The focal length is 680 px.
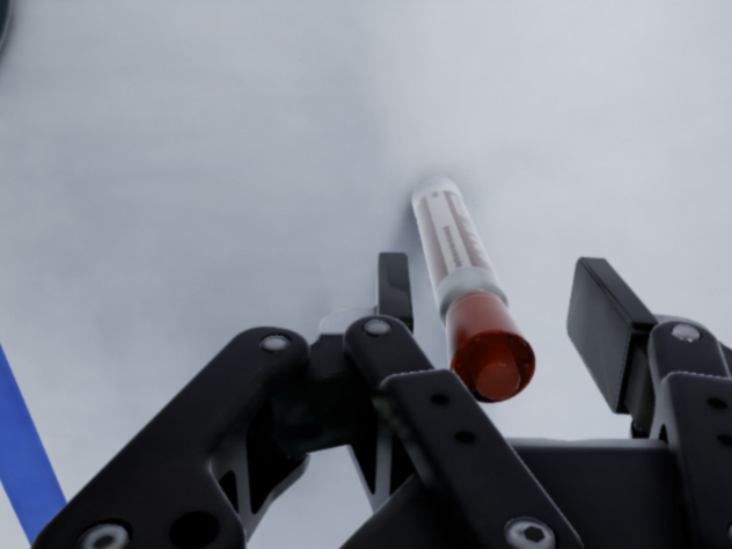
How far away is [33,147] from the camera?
0.240 m

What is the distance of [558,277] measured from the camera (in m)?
0.263

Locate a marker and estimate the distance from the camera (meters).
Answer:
(456, 268), 0.172 meters

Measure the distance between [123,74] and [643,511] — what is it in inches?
8.21

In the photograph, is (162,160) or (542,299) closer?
(162,160)

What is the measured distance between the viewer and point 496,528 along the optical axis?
0.075 meters

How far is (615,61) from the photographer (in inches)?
9.04

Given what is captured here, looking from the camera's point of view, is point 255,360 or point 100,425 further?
point 100,425

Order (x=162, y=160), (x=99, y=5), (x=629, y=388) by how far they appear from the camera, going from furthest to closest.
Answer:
(x=162, y=160) > (x=99, y=5) > (x=629, y=388)

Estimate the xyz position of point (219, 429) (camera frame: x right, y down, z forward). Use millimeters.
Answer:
(-21, 22, 98)

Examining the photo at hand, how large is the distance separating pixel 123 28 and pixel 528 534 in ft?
0.684

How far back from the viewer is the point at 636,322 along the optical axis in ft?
0.443

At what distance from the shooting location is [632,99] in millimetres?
235

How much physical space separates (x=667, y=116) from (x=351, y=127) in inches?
4.40

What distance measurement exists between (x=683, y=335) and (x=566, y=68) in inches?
5.26

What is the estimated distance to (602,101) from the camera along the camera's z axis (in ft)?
0.771

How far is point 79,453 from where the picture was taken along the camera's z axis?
294 mm

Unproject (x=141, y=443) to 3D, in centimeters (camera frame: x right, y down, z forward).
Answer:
(-3.1, 2.3, 9.5)
